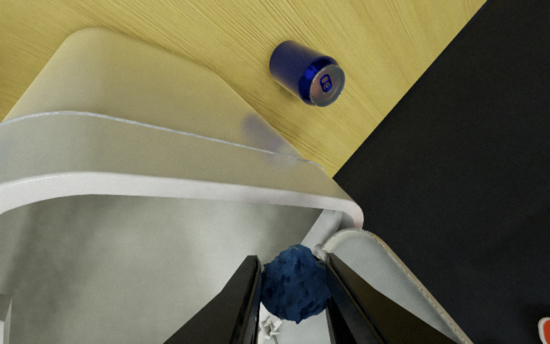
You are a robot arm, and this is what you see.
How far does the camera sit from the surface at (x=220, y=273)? about 31.7 centimeters
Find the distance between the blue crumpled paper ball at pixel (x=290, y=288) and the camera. about 9.8 centimeters
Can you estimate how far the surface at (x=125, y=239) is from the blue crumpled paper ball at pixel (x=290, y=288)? about 28.3 centimeters
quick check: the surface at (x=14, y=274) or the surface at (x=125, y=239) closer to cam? the surface at (x=14, y=274)
